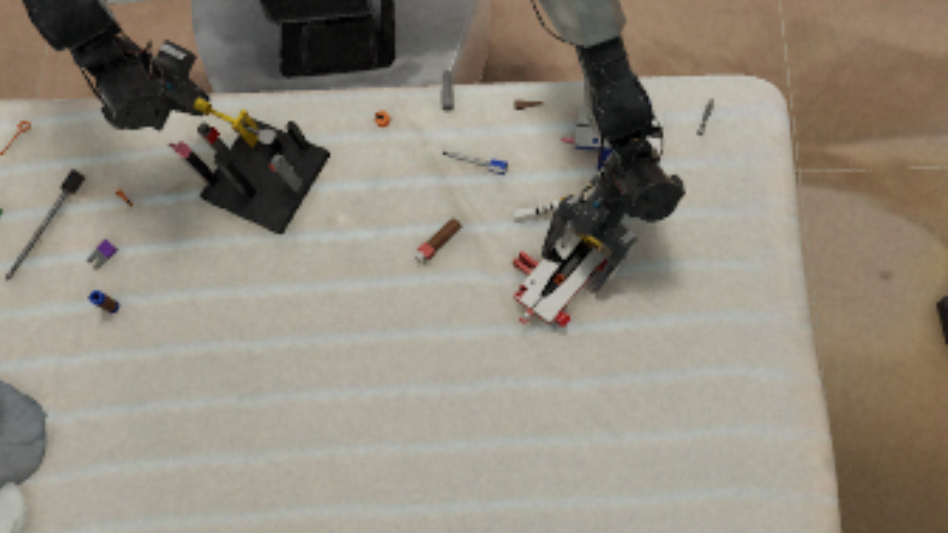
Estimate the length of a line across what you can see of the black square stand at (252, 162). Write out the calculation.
Real span: about 17.2 cm
Edge pixels: (197, 130), (307, 195)
Apparent span = sqrt((307 - 197)^2 + (195 - 130)^2) = 128 px
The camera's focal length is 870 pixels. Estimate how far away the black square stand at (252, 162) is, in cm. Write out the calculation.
Distance = focal length * real span / apparent span = 870 * 17.2 / 128 = 116.9 cm
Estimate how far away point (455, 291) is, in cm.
121.8
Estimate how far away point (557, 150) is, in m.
1.286
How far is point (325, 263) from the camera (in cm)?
124.6
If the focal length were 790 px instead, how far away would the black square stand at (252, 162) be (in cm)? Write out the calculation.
Distance = focal length * real span / apparent span = 790 * 17.2 / 128 = 106.2 cm
